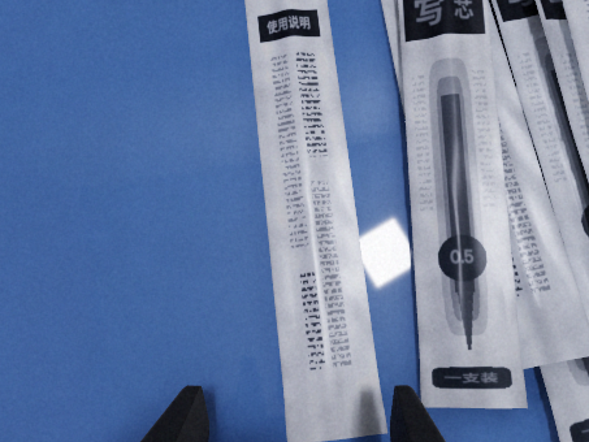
Measured from the camera, point column 512, row 21 is 5 inches away.
In camera coordinates, point column 450, row 293 has a depth of 5 inches.
The distance from point column 518, row 217 to point column 450, row 293 is 1 inch.
Point column 571, row 185 has a depth from the camera of 5 inches.
From the viewpoint of this photo, point column 518, row 217 is 5 inches away.
The depth at point column 588, row 125 is 5 inches.
